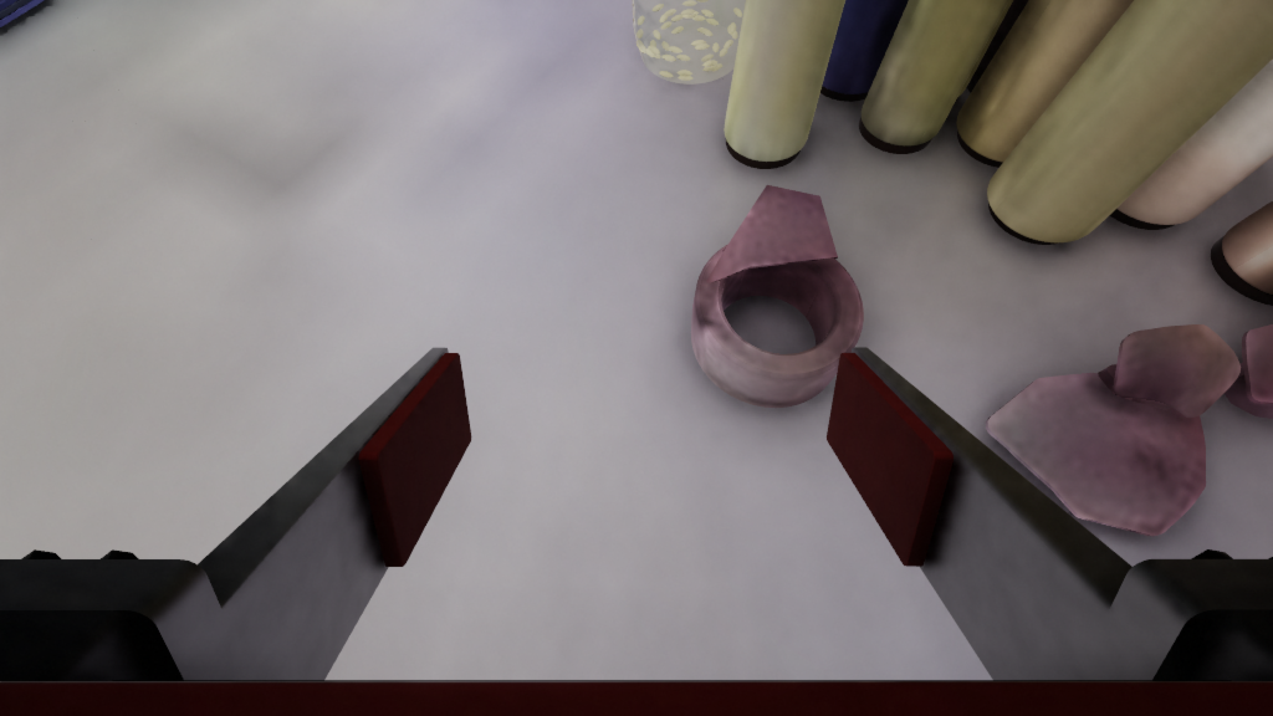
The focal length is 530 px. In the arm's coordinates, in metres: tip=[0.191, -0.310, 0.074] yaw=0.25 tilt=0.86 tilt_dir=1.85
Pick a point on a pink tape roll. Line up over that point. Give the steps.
Pink tape roll: pixel (799, 245)
Where the gripper would land: (654, 478)
Error right in the image: about 0.058 m
Error up in the image: about 0.081 m
Image right, in the arm's axes = (cos(yaw), sin(yaw)) = (cos(0.25), sin(0.25)) = (0.969, 0.247)
Image up, in the arm's axes = (-sin(yaw), cos(yaw)) = (-0.247, 0.969)
Move = error right * image right + error up * image up = 0.058 * (0.969, 0.247) + 0.081 * (-0.247, 0.969) = (0.036, 0.093) m
Goal = tip + move = (0.191, -0.310) + (0.036, 0.093) = (0.227, -0.217) m
Length of the move = sqrt(0.036^2 + 0.093^2) = 0.100 m
Lined up already (within 0.02 m)? 0.100 >= 0.02, so no
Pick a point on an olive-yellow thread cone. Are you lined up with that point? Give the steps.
Olive-yellow thread cone: pixel (1136, 113)
Where the gripper would land: (654, 478)
Error right in the image: about 0.165 m
Error up in the image: about 0.104 m
Image right, in the arm's axes = (cos(yaw), sin(yaw)) = (cos(0.25), sin(0.25)) = (0.969, 0.247)
Image up, in the arm's axes = (-sin(yaw), cos(yaw)) = (-0.247, 0.969)
Move = error right * image right + error up * image up = 0.165 * (0.969, 0.247) + 0.104 * (-0.247, 0.969) = (0.134, 0.142) m
Goal = tip + move = (0.191, -0.310) + (0.134, 0.142) = (0.325, -0.168) m
Length of the move = sqrt(0.134^2 + 0.142^2) = 0.195 m
Lined up (within 0.02 m)? 0.195 >= 0.02, so no
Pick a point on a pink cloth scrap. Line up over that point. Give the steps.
Pink cloth scrap: pixel (1138, 459)
Where the gripper would land: (654, 478)
Error right in the image: about 0.164 m
Error up in the image: about 0.000 m
Image right, in the arm's axes = (cos(yaw), sin(yaw)) = (cos(0.25), sin(0.25)) = (0.969, 0.247)
Image up, in the arm's axes = (-sin(yaw), cos(yaw)) = (-0.247, 0.969)
Move = error right * image right + error up * image up = 0.164 * (0.969, 0.247) + 0.000 * (-0.247, 0.969) = (0.159, 0.041) m
Goal = tip + move = (0.191, -0.310) + (0.159, 0.041) = (0.350, -0.269) m
Length of the move = sqrt(0.159^2 + 0.041^2) = 0.164 m
Lined up already (within 0.02 m)? 0.164 >= 0.02, so no
